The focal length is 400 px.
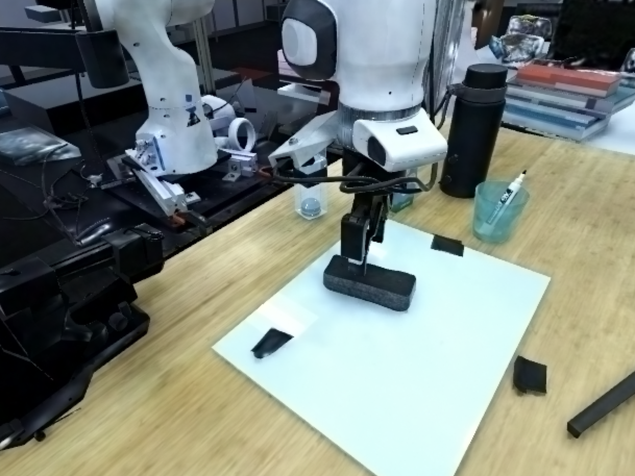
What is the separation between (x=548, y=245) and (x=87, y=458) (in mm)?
712

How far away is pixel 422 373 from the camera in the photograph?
0.482 meters

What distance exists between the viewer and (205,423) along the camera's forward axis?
431mm

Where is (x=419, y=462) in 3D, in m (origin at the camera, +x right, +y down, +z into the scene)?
(0.097, 0.219, 0.400)

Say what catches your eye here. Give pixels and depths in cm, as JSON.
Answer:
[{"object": "black block", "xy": [372, 285], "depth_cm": 56.1}, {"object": "book", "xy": [540, 110], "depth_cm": 116.7}, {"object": "black bottle", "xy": [466, 139], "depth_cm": 74.1}, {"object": "teal cup", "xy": [487, 211], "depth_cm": 65.7}, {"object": "white board", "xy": [440, 393], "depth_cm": 46.1}]

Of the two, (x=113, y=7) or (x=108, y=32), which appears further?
(x=113, y=7)

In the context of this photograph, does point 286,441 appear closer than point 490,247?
Yes

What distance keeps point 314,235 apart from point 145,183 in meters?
0.440

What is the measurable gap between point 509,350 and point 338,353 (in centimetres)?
20.7

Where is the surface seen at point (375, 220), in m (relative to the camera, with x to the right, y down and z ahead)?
(0.068, -0.021, 0.493)

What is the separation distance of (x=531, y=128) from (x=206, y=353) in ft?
3.606

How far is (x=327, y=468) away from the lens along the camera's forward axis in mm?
397

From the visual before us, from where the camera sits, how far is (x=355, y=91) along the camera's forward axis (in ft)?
1.316

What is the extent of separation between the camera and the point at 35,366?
41.3 cm

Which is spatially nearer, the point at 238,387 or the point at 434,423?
the point at 434,423

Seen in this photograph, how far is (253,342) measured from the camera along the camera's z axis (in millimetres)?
516

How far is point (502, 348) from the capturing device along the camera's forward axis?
0.512m

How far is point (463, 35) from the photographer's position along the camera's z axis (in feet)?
4.871
